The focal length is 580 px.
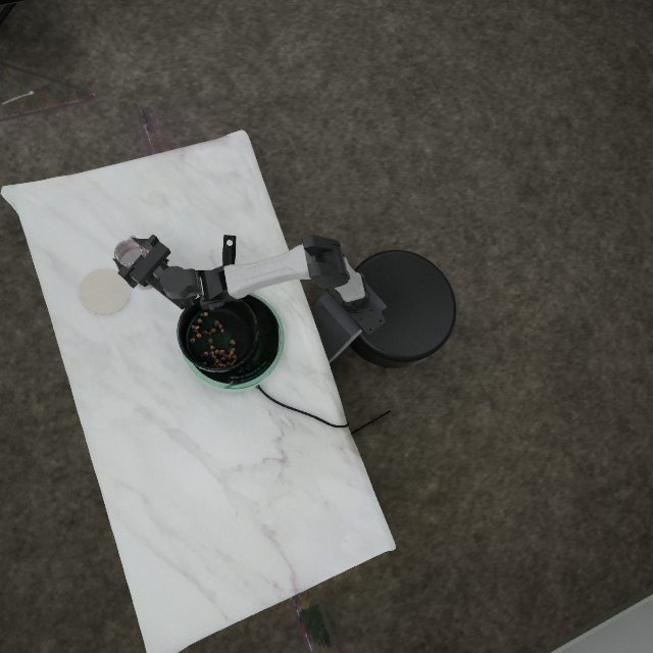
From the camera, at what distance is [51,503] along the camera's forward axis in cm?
203.0

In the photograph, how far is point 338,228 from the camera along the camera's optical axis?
8.136 ft

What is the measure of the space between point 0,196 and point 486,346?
2.036m

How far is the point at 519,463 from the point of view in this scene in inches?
93.09

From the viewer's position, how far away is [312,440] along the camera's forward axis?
1525 millimetres

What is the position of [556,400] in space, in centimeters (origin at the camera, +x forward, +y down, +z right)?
(246.2, 31.2, 97.1)

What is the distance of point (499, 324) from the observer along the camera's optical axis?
2.501 m

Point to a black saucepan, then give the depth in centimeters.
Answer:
[233, 313], 147.9 centimeters

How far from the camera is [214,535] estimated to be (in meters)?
1.427

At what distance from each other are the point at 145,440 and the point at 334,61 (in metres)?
2.000

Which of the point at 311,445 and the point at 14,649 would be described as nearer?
the point at 311,445

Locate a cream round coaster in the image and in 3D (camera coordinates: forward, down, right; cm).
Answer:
(96, 290), at (151.9, -9.4, -59.9)

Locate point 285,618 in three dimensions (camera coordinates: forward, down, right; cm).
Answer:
(207.0, 103.8, -14.7)

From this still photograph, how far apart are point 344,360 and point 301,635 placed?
1008 millimetres

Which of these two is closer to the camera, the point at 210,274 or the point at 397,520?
the point at 210,274

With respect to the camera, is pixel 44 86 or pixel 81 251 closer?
pixel 81 251

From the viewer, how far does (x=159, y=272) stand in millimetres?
1215

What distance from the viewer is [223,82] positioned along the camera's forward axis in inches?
100.61

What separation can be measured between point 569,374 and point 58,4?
106.73 inches
